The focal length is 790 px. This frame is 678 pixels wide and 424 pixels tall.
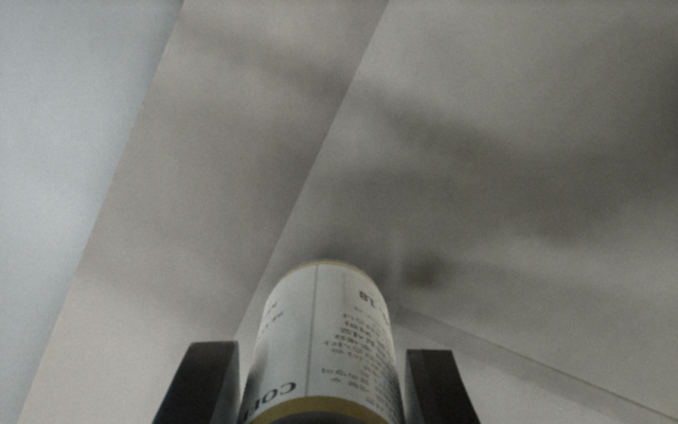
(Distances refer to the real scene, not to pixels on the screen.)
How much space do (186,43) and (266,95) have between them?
0.061 ft

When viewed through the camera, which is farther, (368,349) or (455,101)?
(455,101)

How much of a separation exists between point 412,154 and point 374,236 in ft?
0.06

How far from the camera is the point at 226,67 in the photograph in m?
0.16

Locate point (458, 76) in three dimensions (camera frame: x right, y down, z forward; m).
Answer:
(0.024, -0.027, 0.158)

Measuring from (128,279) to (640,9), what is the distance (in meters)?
0.12

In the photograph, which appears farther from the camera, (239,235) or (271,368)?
(239,235)

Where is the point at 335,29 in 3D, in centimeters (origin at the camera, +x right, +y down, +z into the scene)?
(-0.1, -3.6, 15.6)

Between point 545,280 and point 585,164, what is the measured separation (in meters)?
0.03

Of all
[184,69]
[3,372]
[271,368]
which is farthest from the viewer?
[3,372]

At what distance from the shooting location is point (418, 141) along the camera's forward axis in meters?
0.16

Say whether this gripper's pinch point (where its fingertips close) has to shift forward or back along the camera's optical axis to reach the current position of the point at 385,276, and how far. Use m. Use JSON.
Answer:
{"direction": "forward", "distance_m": 0.046}

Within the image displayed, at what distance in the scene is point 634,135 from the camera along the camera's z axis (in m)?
0.16

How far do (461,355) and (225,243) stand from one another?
57 millimetres

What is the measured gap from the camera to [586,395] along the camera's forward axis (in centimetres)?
17.4

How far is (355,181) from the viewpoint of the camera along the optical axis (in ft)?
0.53

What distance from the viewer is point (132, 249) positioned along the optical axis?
166 millimetres

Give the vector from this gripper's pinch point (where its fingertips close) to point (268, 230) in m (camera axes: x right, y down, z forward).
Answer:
(-0.012, -0.025, 0.043)

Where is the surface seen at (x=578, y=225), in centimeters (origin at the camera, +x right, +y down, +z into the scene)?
(5.0, 0.3, 16.5)

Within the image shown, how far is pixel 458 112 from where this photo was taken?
0.523ft

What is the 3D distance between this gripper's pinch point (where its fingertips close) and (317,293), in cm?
1.8

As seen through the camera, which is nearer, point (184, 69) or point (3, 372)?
point (184, 69)

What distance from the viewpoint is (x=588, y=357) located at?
0.17 metres

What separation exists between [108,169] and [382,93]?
7.3cm

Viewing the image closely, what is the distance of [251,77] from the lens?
0.518ft

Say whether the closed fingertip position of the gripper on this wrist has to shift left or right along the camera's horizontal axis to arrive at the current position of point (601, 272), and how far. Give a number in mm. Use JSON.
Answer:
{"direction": "right", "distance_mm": 58}

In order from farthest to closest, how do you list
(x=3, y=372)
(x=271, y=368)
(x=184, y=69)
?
1. (x=3, y=372)
2. (x=184, y=69)
3. (x=271, y=368)
